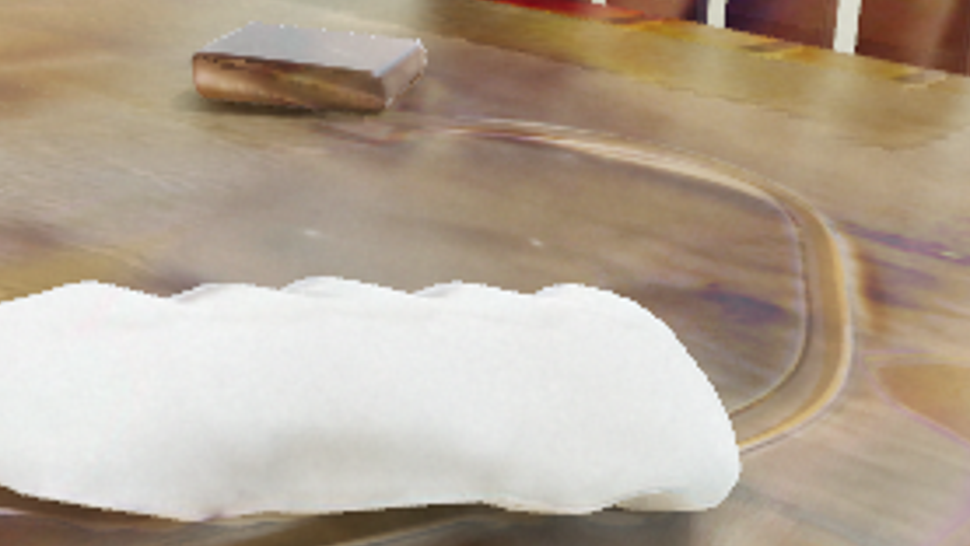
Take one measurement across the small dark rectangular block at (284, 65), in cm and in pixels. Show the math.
True size ~ 10.3 cm
Opposite edges: (192, 57), (416, 77)
Apparent size = sqrt((416 - 192)**2 + (77 - 57)**2) = 225 px
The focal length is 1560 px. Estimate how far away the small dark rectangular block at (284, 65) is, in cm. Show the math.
Depth = focal length * true size / apparent size = 1560 * 10.3 / 225 = 71.4 cm
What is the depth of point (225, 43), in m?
0.729
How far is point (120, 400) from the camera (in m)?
0.366
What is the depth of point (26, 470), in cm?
36.2
